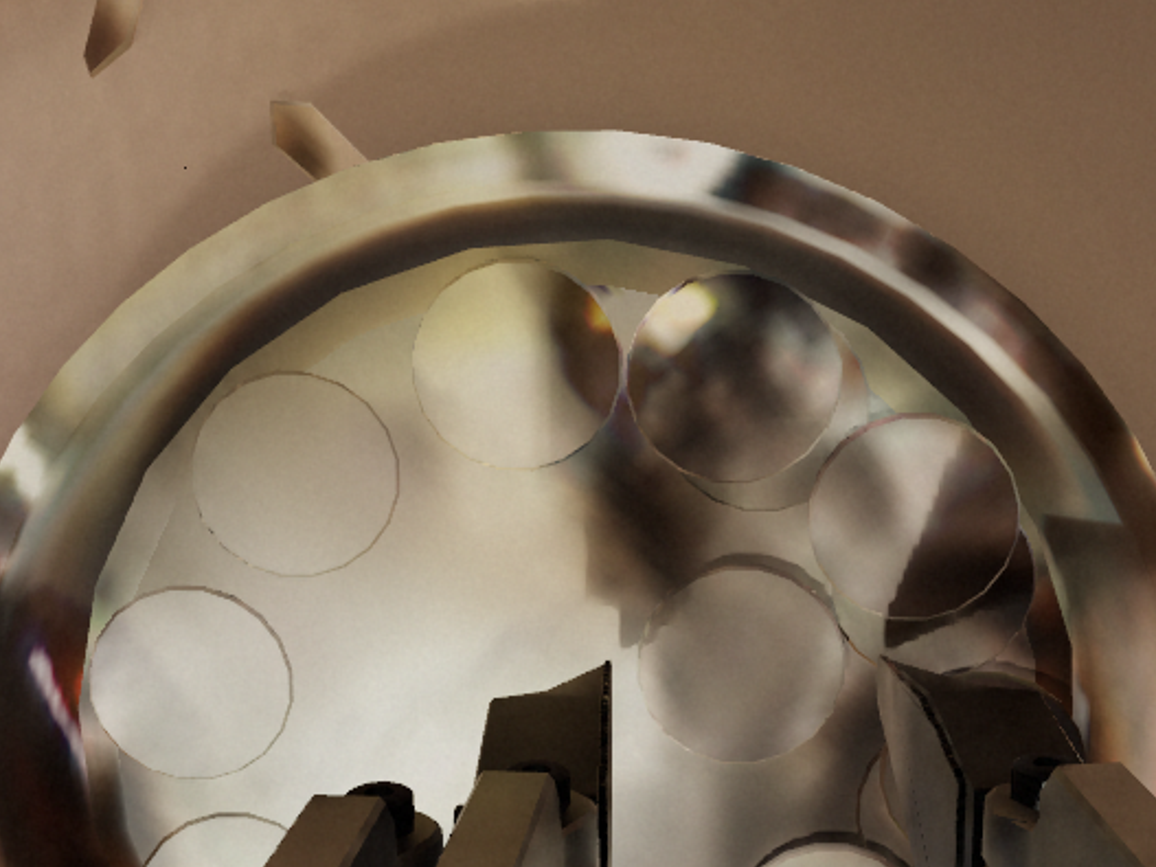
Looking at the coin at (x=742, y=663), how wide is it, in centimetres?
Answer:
2.4
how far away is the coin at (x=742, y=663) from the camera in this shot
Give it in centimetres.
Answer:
24.0
